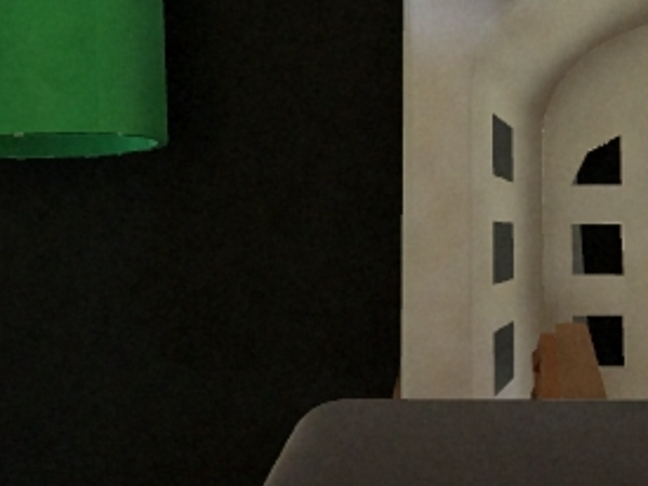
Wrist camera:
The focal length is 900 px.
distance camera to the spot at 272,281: 14.8 cm
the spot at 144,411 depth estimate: 15.2 cm
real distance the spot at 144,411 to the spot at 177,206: 3.2 cm
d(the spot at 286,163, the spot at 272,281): 1.9 cm
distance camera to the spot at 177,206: 15.1 cm
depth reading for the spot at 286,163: 14.8 cm
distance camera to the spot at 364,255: 14.6 cm
